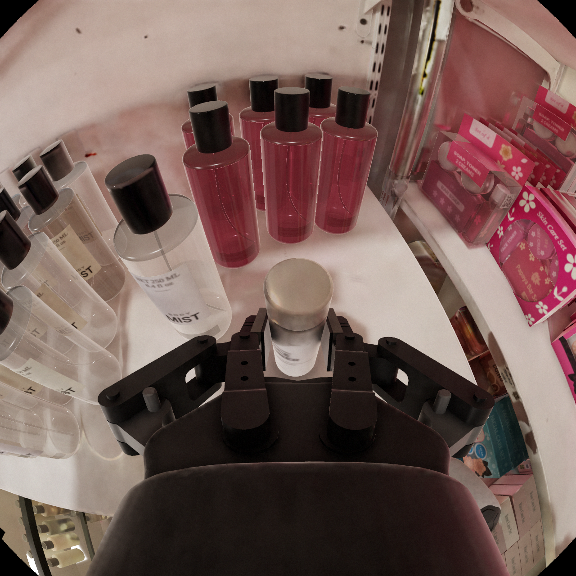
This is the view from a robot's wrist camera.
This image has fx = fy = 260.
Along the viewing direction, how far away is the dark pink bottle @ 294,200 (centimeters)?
around 23.0 cm
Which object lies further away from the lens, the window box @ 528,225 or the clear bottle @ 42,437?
the window box
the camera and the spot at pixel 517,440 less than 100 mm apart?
no
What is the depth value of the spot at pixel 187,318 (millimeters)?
around 174 mm
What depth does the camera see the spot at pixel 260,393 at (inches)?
around 2.6 in
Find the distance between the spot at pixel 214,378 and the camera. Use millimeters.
around 109 mm
